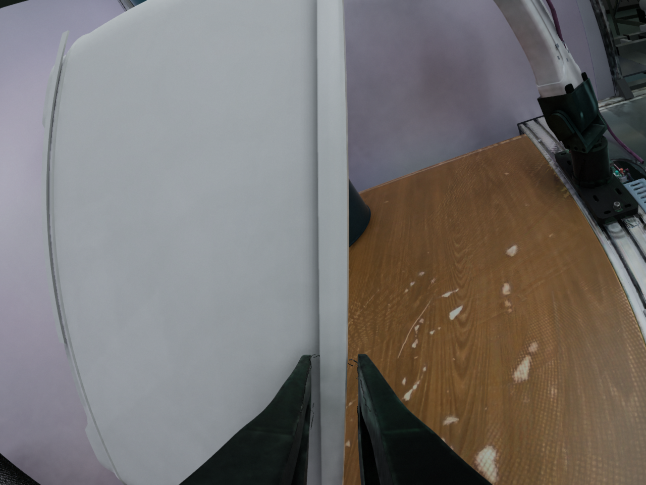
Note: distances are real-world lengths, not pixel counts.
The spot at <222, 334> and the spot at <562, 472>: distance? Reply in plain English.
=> A straight line from the spot at <222, 334> to the spot at <562, 472> would be 28.0 centimetres long.
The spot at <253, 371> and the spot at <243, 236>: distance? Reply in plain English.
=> A straight line from the spot at <253, 371> to the spot at <243, 236> would be 4.8 centimetres long.
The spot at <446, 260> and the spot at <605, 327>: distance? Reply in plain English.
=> A straight line from the spot at <446, 260> to the spot at <605, 327> would be 24.5 centimetres long.
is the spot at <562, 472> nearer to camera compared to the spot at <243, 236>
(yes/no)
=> no
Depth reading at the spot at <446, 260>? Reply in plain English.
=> As far as I can tell, the spot at <446, 260> is 43.2 centimetres from the camera.
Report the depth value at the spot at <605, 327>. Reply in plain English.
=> Along the camera's viewing axis, the spot at <605, 327> is 21.9 centimetres out.
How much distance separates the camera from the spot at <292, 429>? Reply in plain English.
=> The spot at <292, 429> is at a depth of 5.4 centimetres.
